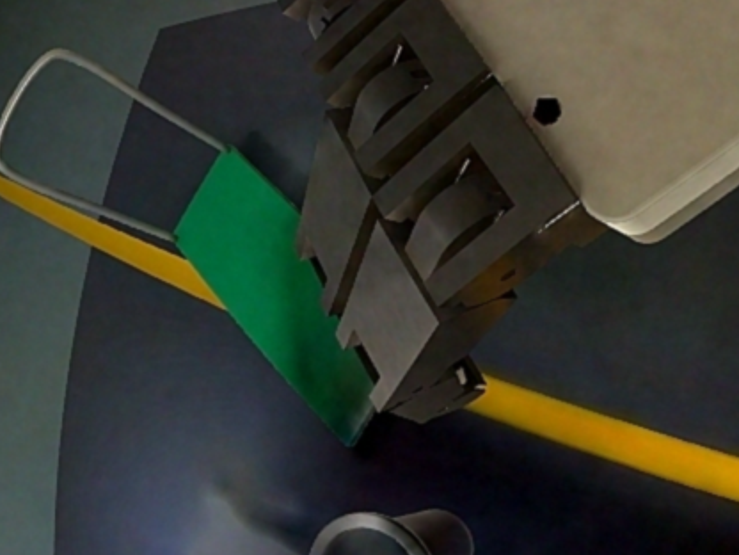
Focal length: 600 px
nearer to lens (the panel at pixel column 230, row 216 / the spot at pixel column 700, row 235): The spot at pixel column 700, row 235.
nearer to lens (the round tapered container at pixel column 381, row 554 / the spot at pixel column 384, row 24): The spot at pixel column 384, row 24.
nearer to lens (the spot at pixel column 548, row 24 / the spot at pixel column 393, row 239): The spot at pixel column 548, row 24.
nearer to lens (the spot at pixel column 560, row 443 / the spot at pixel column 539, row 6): The spot at pixel column 539, row 6.
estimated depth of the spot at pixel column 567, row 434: 1236 millimeters.
